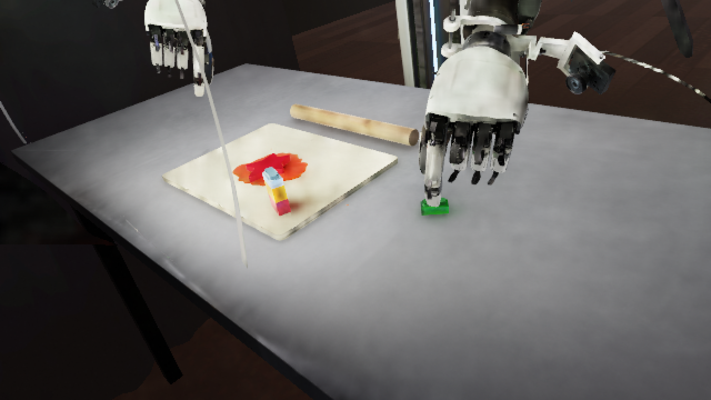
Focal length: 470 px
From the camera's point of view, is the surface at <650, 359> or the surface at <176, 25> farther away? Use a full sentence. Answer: Between the surface at <176, 25> and the surface at <650, 359>, the more distant from the lens is the surface at <176, 25>.
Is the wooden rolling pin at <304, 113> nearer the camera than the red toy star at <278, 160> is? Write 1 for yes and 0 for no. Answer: 0
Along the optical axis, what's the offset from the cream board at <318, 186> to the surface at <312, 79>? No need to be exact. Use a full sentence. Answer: The depth gap between the cream board at <318, 186> and the farther surface at <312, 79> is 18 inches.
